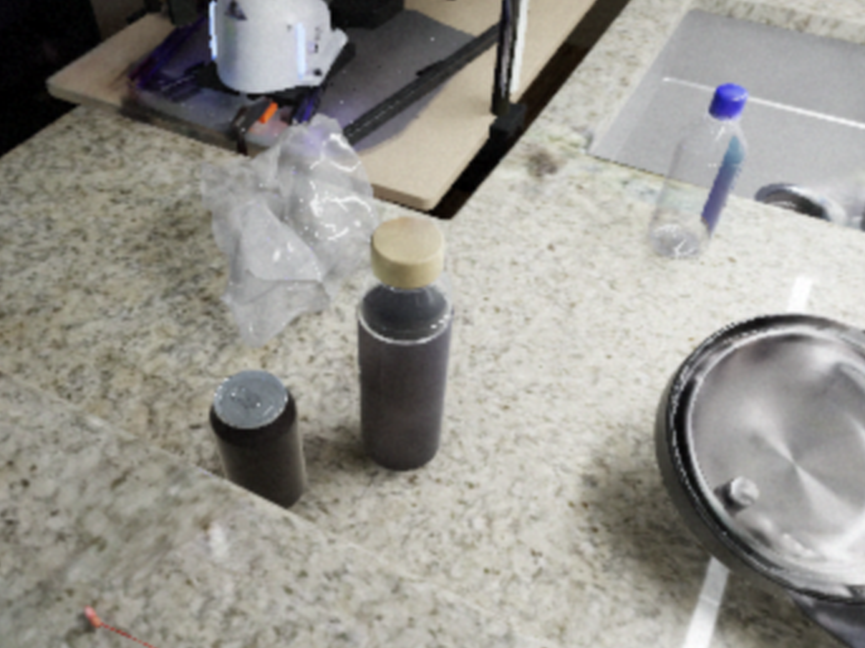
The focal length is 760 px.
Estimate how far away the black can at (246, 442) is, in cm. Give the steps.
Actual span ≈ 6.2 cm
Endpoints: (217, 446), (299, 435)
Span in pixels = √((299 - 217)² + (446 - 435)²) = 83 px
Distance = focal length × actual span / span in pixels = 760 × 6.2 / 83 = 56.8 cm
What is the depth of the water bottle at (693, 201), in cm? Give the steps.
Actual span ≈ 14.8 cm
Endpoints: (674, 256), (721, 121)
Span in pixels = √((721 - 674)² + (256 - 121)²) = 143 px
Distance = focal length × actual span / span in pixels = 760 × 14.8 / 143 = 78.7 cm
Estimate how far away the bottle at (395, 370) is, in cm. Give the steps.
Actual span ≈ 6.9 cm
Endpoints: (358, 370), (448, 370)
Span in pixels = 448 - 358 = 90 px
Distance = focal length × actual span / span in pixels = 760 × 6.9 / 90 = 58.3 cm
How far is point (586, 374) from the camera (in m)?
0.732
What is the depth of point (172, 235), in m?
0.874
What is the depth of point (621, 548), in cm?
61.2
